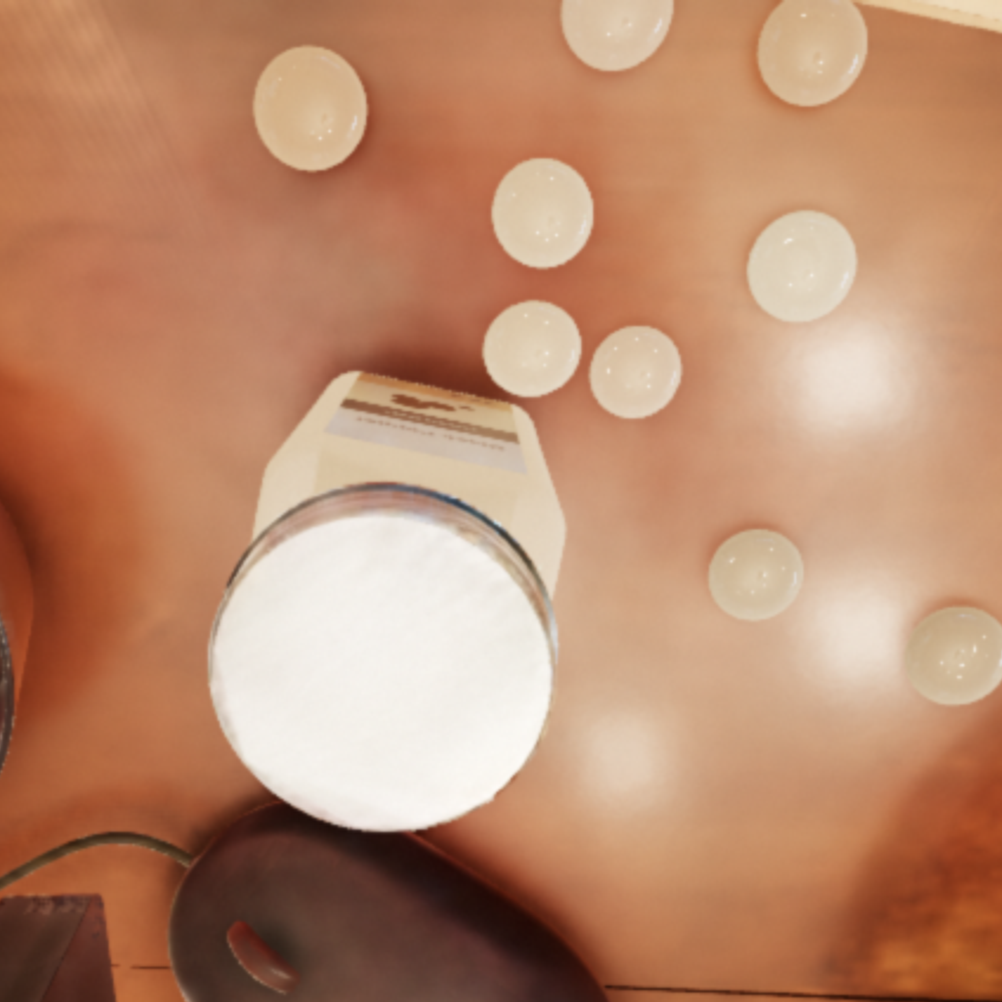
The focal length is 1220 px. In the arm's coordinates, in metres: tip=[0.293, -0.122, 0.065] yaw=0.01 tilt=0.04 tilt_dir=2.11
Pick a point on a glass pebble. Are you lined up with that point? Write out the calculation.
Glass pebble: pixel (518, 365)
Going straight down, the gripper lands at: (553, 706)
Offset right in the picture ≈ -0.003 m
Offset up in the picture ≈ 0.030 m
Picture right, in the arm's axes = (cos(yaw), sin(yaw)) = (cos(0.01), sin(0.01)) = (1.000, 0.010)
Picture up, in the arm's axes = (-sin(yaw), cos(yaw)) = (-0.010, 1.000)
Move = offset right × picture right + offset up × picture up = -0.003 × (1.000, 0.010) + 0.030 × (-0.010, 1.000) = (-0.003, 0.030) m
Target = tip + move = (0.293, -0.122) + (-0.003, 0.030) = (0.290, -0.092) m
Length of the move = √((-0.003)² + 0.030²) = 0.030 m
Lined up (within 0.02 m)? 0.030 ≥ 0.02, so no
